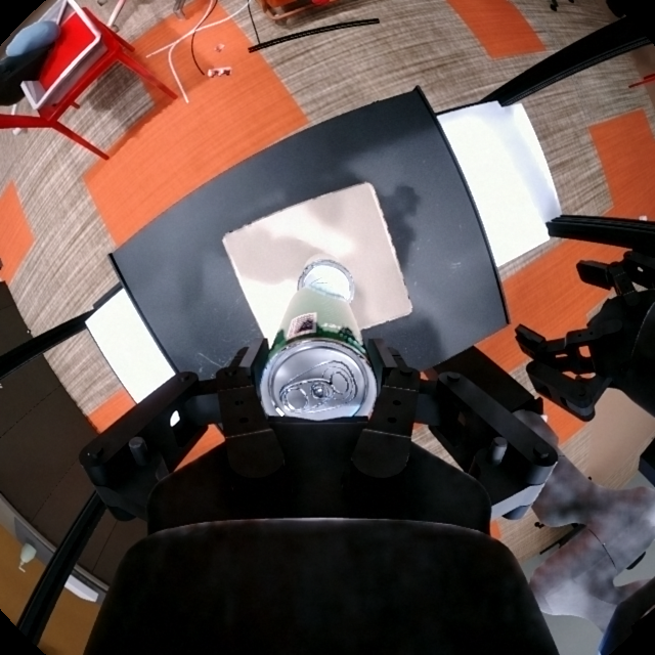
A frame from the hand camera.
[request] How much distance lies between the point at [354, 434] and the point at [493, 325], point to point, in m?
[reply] roughly 0.559 meters
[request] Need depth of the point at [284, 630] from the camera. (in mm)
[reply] Roughly 15 millimeters.
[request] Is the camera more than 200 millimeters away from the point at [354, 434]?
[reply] No.
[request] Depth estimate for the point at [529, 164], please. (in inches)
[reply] Close to 17.0 inches.
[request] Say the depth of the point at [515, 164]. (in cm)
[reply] It's about 43.3 centimeters away.
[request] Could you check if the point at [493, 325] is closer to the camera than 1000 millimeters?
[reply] Yes.
